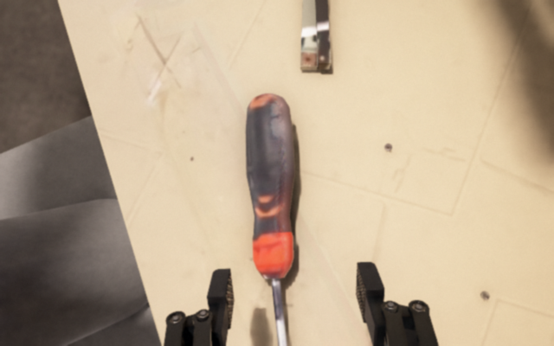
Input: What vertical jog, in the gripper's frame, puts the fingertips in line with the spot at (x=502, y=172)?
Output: Up by 2.2 centimetres.
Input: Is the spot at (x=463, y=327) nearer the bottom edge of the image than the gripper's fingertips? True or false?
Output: True.
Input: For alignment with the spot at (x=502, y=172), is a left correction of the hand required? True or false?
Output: False.
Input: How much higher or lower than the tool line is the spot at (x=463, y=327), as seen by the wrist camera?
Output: Down by 5.2 centimetres.
